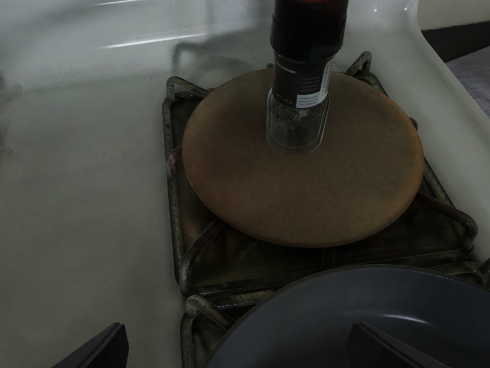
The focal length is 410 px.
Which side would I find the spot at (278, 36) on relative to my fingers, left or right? right
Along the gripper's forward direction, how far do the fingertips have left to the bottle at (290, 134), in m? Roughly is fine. 0.19
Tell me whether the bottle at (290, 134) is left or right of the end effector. right
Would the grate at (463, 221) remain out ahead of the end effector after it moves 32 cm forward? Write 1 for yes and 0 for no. 0
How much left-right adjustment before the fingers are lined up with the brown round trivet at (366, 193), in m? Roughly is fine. right by 0.10
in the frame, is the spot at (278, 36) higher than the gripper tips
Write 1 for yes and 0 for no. 1
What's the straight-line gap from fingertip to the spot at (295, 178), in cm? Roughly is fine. 20
